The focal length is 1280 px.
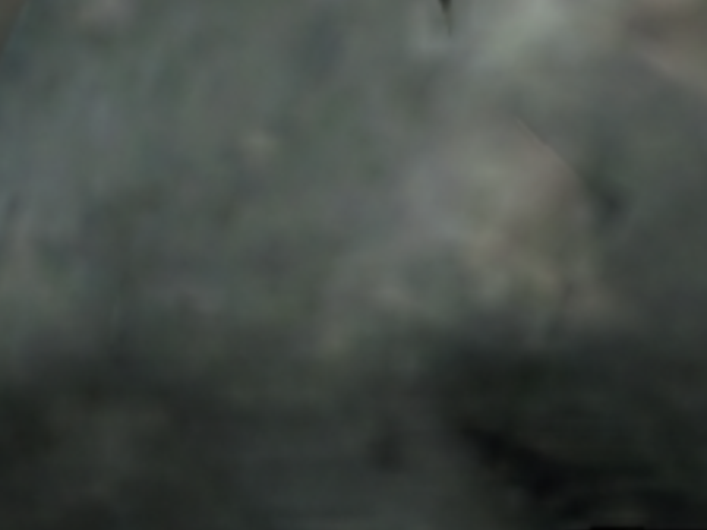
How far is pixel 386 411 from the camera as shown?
6.2cm

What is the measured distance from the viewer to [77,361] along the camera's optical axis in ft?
0.215

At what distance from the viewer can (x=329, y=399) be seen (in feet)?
0.204

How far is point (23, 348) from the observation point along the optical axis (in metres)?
0.067

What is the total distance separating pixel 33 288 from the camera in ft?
0.216

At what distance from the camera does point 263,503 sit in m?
0.066

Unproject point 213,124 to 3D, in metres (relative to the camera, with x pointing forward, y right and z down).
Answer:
(0.060, -0.007, -0.007)

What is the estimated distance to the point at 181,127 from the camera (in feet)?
0.200

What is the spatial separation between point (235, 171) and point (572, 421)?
0.019 metres

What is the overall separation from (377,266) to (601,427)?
1.3 cm

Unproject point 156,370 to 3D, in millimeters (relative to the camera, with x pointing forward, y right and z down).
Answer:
(64, -10, 5)

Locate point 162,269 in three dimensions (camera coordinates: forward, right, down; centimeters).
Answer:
(6.2, -0.9, 0.0)

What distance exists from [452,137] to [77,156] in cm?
2.0

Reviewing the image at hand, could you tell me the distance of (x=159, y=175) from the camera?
61mm

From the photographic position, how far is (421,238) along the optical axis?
56mm
